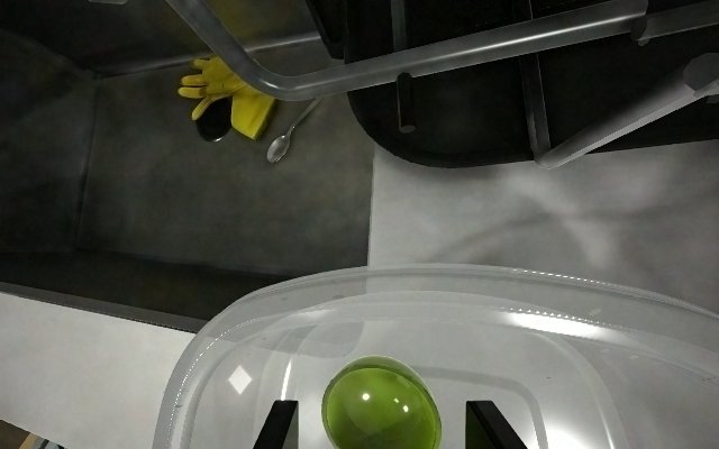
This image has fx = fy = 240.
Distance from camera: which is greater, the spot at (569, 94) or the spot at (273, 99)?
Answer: Looks like the spot at (273, 99).
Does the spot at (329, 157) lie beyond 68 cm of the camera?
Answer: nope
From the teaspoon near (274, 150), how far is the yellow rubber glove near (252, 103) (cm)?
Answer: I get 9.3 cm.
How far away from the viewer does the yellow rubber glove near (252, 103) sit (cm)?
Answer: Around 41.7 cm.
